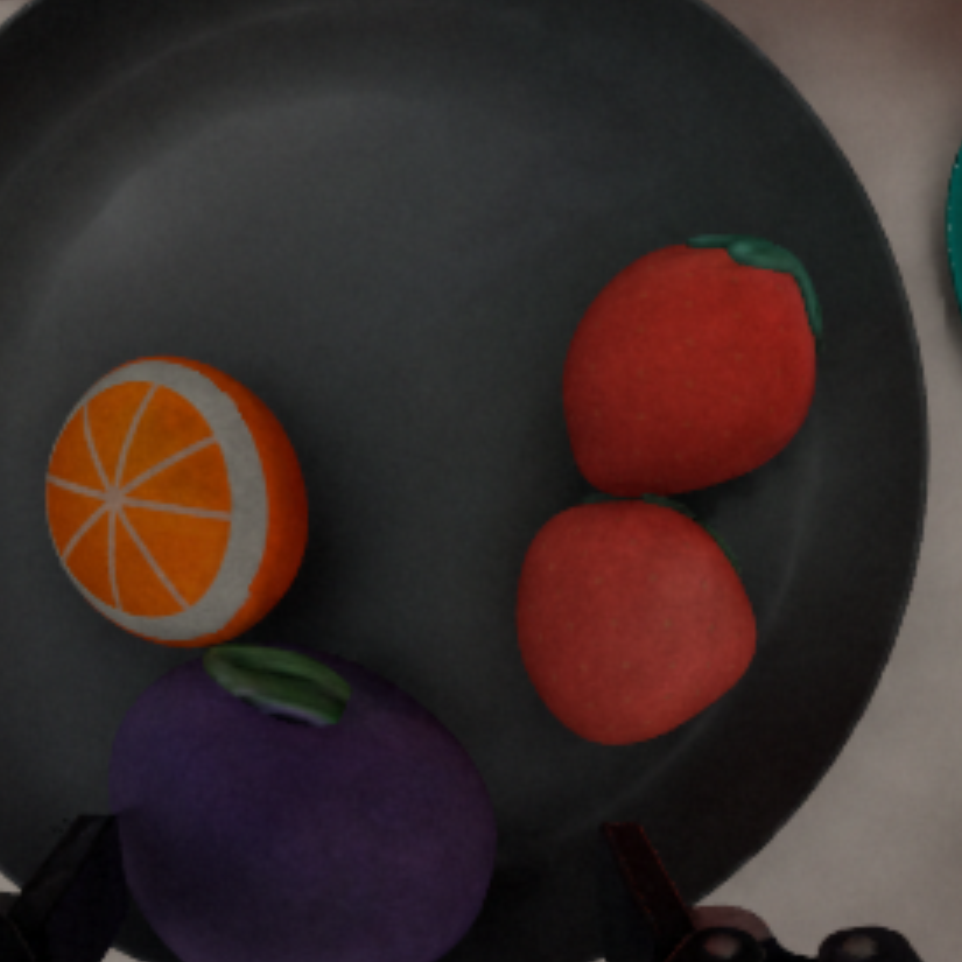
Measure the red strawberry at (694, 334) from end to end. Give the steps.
Physical span ≈ 5.0 cm
Opposite edges: (694, 238), (694, 489)
Span in the image = 489 - 238 = 251 px
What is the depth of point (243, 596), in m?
0.145
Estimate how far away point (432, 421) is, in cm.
18.5
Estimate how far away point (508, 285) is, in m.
0.185
